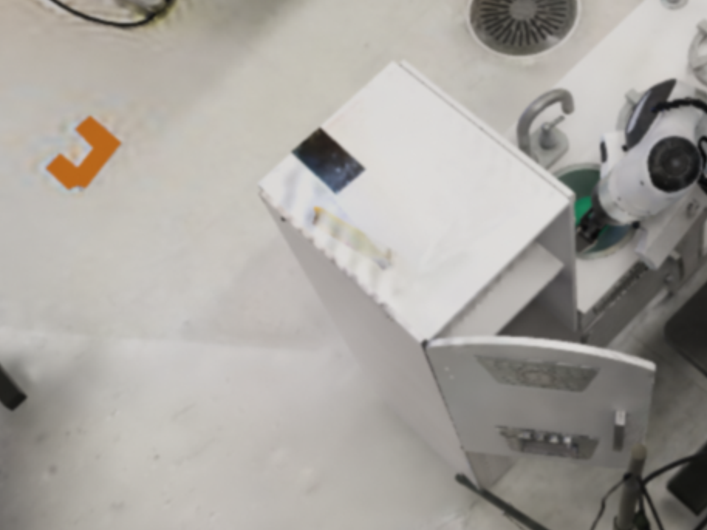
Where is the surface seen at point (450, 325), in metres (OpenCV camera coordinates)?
(0.131, 0.081, 1.502)

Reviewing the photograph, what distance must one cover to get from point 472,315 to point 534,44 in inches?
40.95

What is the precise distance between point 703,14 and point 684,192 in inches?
20.93

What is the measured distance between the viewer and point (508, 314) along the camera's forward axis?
149.3cm

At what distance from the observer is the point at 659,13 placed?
181.9cm

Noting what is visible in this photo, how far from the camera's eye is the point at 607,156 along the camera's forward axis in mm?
1538

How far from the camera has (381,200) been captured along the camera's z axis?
4.435 feet

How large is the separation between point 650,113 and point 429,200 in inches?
13.17

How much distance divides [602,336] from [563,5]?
881mm

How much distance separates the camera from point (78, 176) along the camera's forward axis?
8.098 feet

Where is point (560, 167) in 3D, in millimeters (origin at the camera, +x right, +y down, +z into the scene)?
(325, -153, 1744)

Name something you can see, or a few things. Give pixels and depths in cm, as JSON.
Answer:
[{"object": "white door", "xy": [531, 379], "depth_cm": 128.5}, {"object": "faucet spout", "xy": [522, 138], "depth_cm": 165.3}]

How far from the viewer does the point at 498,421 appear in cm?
149.0

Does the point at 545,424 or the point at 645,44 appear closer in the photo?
the point at 545,424

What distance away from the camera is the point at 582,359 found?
1199 millimetres

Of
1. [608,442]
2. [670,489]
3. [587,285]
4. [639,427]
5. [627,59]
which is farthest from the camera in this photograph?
[670,489]

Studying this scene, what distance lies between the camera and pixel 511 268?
1519 millimetres

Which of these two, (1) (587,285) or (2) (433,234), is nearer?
(2) (433,234)
